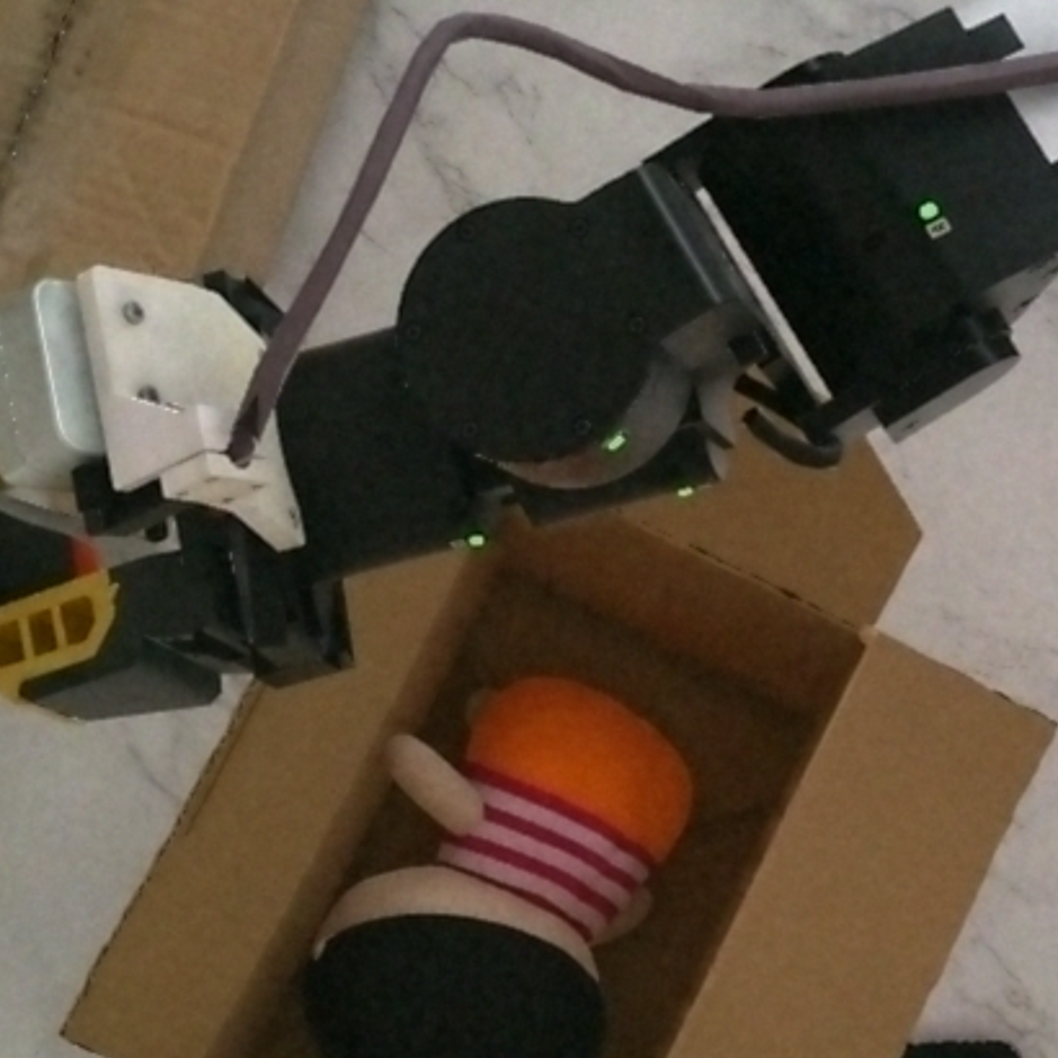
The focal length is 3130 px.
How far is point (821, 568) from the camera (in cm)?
99.4
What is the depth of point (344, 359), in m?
0.751
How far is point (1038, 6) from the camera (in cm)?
74.8
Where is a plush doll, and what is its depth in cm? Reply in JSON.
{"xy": [434, 963], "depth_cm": 102.9}
